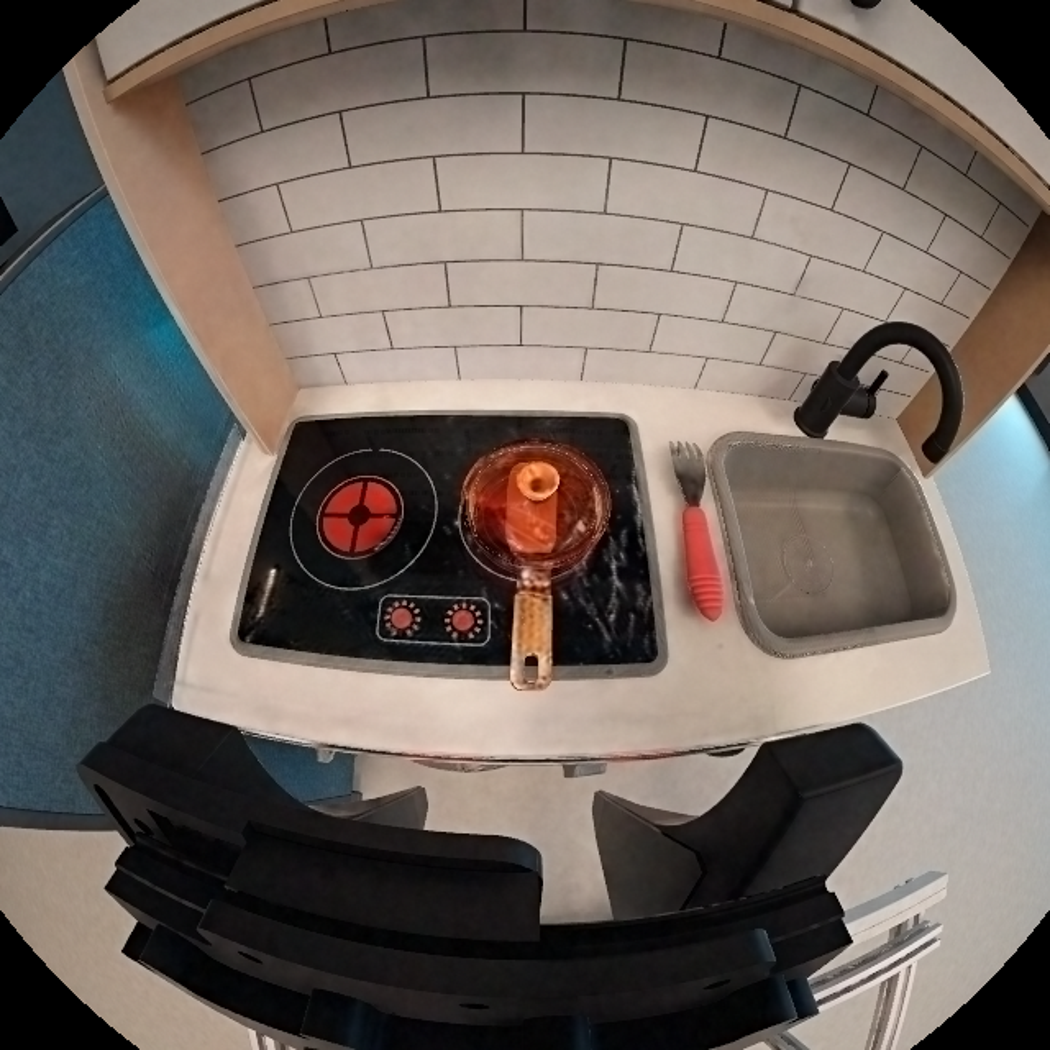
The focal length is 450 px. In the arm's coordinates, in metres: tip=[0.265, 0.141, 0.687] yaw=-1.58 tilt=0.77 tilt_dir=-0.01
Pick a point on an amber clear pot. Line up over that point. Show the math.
Amber clear pot: at (530, 622)
Where the gripper would land: (516, 752)
Gap right in the image ≈ 0.007 m
Gap up in the image ≈ 0.083 m
Image right, in the arm's axes = (cos(yaw), sin(yaw)) = (cos(-1.58), sin(-1.58)) = (-0.009, -1.000)
Image up, in the arm's axes = (-sin(yaw), cos(yaw)) = (1.000, -0.009)
Move = gap right × image right + gap up × image up = 0.007 × (-0.009, -1.000) + 0.083 × (1.000, -0.009) = (0.083, -0.008) m
New position = tip + move = (0.265, 0.141) + (0.083, -0.008) = (0.348, 0.133) m
Length of the move = √(0.083² + (-0.008)²) = 0.083 m
Lined up already (within 0.02 m)? 0.083 ≥ 0.02, so no
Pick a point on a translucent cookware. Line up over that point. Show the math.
Translucent cookware: at (501, 501)
Where the gripper would land: (516, 752)
Gap right in the image ≈ -0.009 m
Gap up in the image ≈ 0.149 m
Image right, in the arm's axes = (cos(yaw), sin(yaw)) = (cos(-1.58), sin(-1.58)) = (-0.009, -1.000)
Image up, in the arm's axes = (-sin(yaw), cos(yaw)) = (1.000, -0.009)
Move = gap right × image right + gap up × image up = -0.009 × (-0.009, -1.000) + 0.149 × (1.000, -0.009) = (0.149, 0.008) m
New position = tip + move = (0.265, 0.141) + (0.149, 0.008) = (0.414, 0.149) m
Length of the move = √(0.149² + 0.008²) = 0.149 m
Lined up already (within 0.02 m)? 0.149 ≥ 0.02, so no
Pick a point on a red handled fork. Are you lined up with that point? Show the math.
Red handled fork: at (699, 575)
Where the gripper would land: (516, 752)
Gap right in the image ≈ 0.112 m
Gap up in the image ≈ 0.117 m
Image right, in the arm's axes = (cos(yaw), sin(yaw)) = (cos(-1.58), sin(-1.58)) = (-0.009, -1.000)
Image up, in the arm's axes = (-sin(yaw), cos(yaw)) = (1.000, -0.009)
Move = gap right × image right + gap up × image up = 0.112 × (-0.009, -1.000) + 0.117 × (1.000, -0.009) = (0.116, -0.113) m
New position = tip + move = (0.265, 0.141) + (0.116, -0.113) = (0.381, 0.028) m
Length of the move = √(0.116² + (-0.113)²) = 0.162 m
Lined up (within 0.02 m)? 0.162 ≥ 0.02, so no
